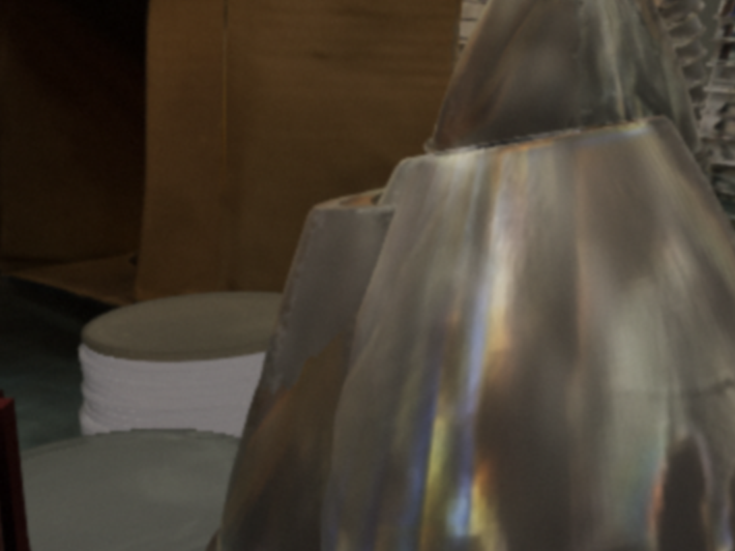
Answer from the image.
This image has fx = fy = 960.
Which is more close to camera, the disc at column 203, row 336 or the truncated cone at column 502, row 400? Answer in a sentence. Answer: It looks like the truncated cone is nearer.
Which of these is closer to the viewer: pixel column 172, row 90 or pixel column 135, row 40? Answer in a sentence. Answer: Pixel column 172, row 90 is nearer.
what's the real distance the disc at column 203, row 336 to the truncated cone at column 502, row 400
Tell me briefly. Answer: About 0.259 metres, straight-line.
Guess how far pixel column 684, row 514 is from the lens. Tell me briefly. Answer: Around 0.092 metres.
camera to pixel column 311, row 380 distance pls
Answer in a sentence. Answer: It's 0.110 metres away.
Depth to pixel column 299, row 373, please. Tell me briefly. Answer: 0.112 metres or so.
